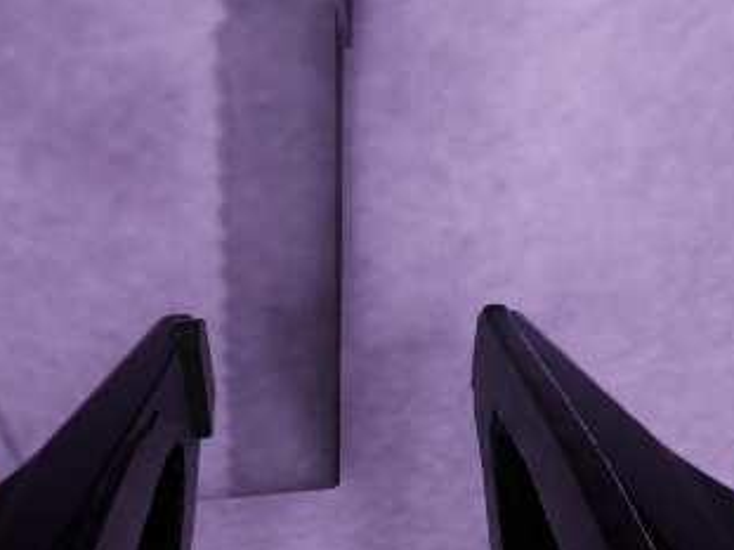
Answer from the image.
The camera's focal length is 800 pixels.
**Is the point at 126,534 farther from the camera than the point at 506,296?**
no

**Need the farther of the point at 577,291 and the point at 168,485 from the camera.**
point at 577,291

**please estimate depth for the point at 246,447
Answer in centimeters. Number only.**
12.8

